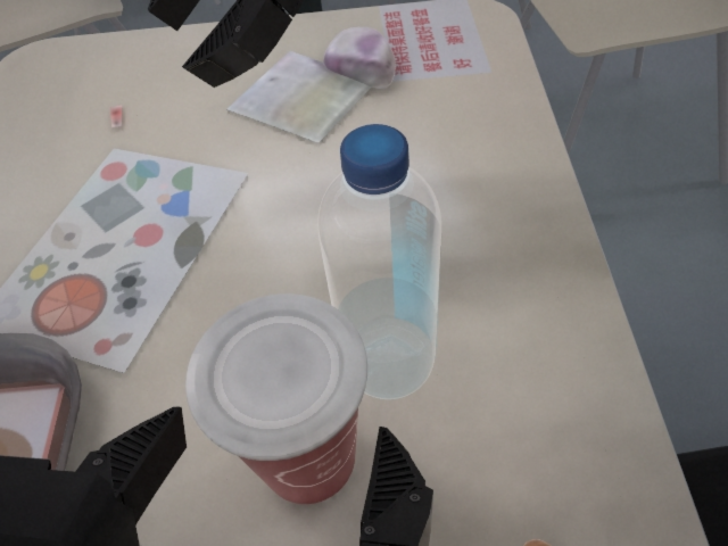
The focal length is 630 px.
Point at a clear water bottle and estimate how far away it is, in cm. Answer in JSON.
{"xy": [381, 284], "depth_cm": 32.1}
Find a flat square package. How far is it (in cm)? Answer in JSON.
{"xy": [281, 92], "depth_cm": 63.9}
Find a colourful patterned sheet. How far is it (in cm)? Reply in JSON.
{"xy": [150, 205], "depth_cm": 56.4}
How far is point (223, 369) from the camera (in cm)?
32.3
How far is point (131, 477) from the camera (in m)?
0.293
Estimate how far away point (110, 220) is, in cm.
55.6
